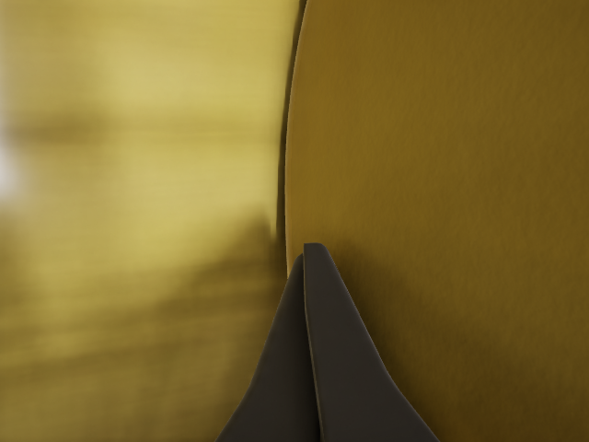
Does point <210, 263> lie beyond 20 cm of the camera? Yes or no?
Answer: no
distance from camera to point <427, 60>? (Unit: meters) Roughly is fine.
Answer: 0.08 m
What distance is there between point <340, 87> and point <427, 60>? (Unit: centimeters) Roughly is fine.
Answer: 2 cm
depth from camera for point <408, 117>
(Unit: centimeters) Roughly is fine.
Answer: 8 cm
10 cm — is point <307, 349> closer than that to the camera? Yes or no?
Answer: yes
